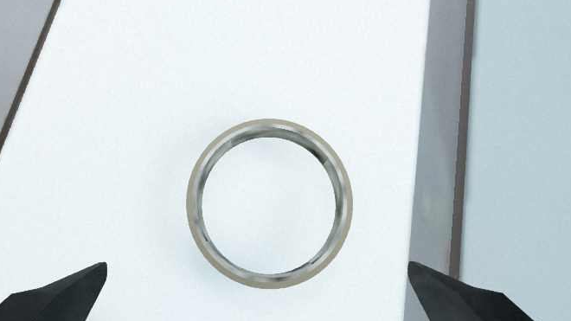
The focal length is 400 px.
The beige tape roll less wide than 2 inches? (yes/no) no
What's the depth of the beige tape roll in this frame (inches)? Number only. 8.3
